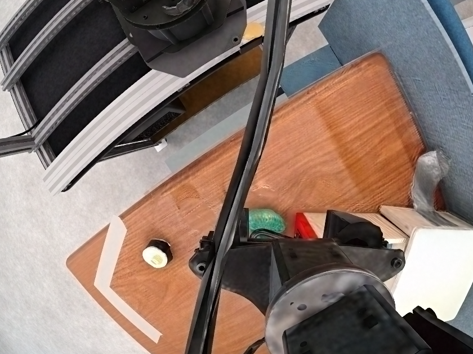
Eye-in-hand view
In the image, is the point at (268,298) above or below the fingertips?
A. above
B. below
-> B
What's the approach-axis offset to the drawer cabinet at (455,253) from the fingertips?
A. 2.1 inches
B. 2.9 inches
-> B
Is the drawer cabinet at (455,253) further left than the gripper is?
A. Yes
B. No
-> B
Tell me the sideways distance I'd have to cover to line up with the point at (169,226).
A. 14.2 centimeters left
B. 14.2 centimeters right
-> A
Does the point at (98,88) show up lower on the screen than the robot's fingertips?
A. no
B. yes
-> A
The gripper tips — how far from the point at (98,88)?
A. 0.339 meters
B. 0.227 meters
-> A
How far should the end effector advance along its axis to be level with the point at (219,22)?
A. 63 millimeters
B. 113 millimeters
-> B
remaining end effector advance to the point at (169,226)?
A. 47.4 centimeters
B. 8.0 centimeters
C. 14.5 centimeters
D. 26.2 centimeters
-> C
